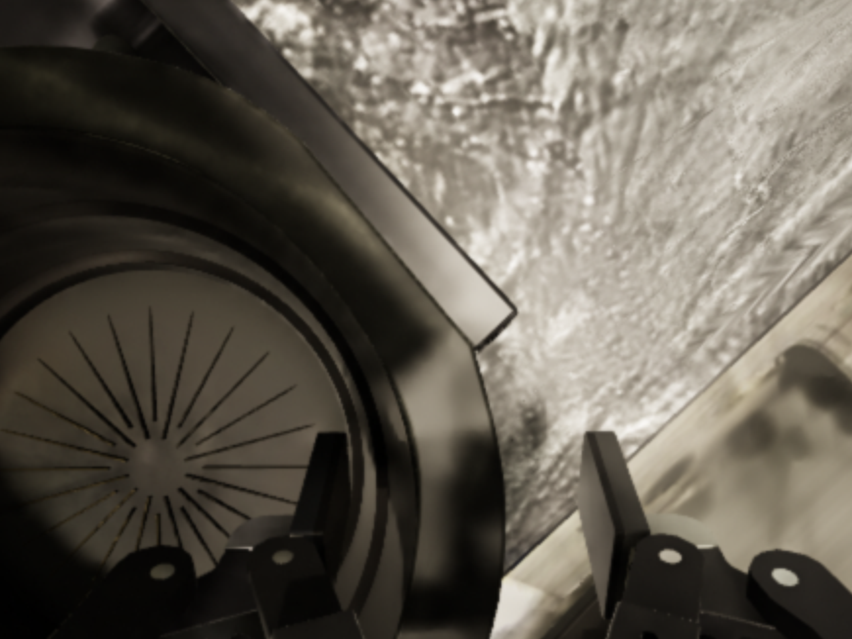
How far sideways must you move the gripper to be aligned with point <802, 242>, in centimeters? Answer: right by 11
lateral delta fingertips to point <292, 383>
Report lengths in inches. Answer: left by 2
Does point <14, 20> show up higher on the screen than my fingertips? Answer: yes
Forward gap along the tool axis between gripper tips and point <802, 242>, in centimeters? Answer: 8
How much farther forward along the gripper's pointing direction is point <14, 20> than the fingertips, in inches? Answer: 4
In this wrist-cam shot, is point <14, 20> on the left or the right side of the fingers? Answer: left
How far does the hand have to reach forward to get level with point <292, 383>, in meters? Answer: 0.05
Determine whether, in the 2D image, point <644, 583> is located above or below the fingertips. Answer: below
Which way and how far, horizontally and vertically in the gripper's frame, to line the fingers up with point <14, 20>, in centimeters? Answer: left by 13, up by 9
